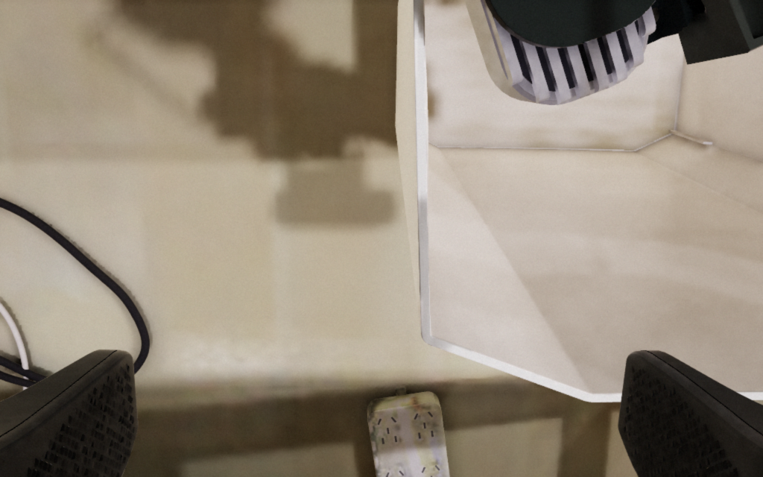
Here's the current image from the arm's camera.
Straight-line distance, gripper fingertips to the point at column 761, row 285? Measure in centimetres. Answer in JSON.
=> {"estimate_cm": 26.7}
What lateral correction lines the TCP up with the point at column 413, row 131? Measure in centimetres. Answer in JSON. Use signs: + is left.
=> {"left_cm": -1.4}
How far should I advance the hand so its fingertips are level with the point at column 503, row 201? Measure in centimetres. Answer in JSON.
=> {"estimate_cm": 34.2}
